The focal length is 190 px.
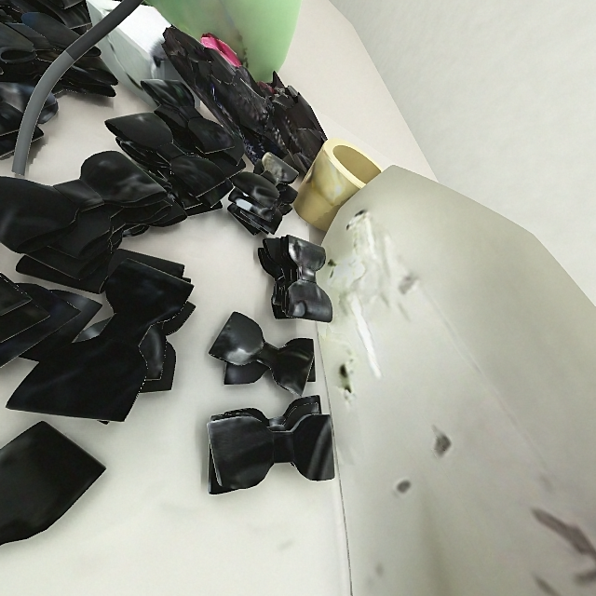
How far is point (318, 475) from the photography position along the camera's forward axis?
0.337 feet

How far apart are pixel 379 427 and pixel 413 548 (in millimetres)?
67

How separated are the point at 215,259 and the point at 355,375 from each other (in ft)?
0.461

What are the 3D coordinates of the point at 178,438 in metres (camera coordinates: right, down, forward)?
(-0.061, 0.072, 0.100)

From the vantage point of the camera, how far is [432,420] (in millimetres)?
146

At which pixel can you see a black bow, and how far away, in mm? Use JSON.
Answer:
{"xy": [10, 320], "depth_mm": 69}

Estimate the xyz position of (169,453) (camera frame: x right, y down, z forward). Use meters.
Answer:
(-0.063, 0.077, 0.096)

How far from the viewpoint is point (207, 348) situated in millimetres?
122

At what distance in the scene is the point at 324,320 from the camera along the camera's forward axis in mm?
127

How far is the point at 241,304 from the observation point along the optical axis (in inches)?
5.70

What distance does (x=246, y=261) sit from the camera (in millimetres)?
162

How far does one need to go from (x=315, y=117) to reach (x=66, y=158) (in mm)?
230

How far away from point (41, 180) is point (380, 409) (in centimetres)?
26.6

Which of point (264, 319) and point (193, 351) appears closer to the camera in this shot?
point (193, 351)

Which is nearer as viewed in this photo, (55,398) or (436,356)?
(55,398)

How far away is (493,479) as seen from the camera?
126mm

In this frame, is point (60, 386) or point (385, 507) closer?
point (60, 386)

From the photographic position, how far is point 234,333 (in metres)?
0.119
